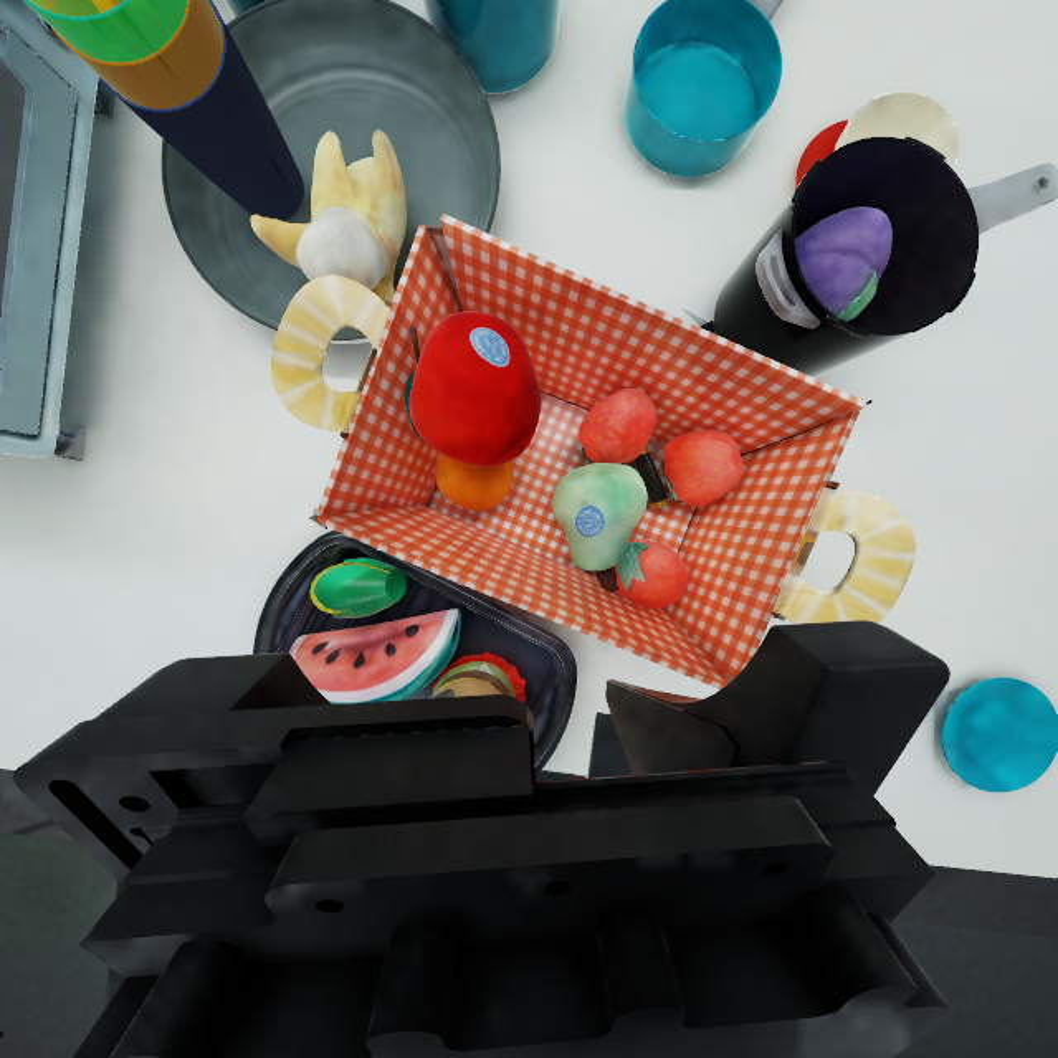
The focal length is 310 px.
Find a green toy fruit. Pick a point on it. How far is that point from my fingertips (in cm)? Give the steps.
Where the fingertips would meet: at (531, 693), depth ≈ 15.1 cm
Green toy fruit: at (597, 544), depth ≈ 22.0 cm
Forward = object depth - fingertip depth = 22.0 - 15.1 = 6.9 cm
Right of the fingertips ≈ 4.8 cm
Down from the fingertips ≈ -6.8 cm
Total distance = √(forward² + right² + down²) = √(6.9² + 4.8² + (-6.8)²) = 10.8 cm
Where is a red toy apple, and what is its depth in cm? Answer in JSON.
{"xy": [478, 389], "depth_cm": 14.9}
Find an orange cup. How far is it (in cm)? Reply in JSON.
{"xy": [190, 55], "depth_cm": 16.5}
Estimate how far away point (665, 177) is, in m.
0.261
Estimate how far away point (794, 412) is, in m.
0.187
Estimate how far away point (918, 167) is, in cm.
18.5
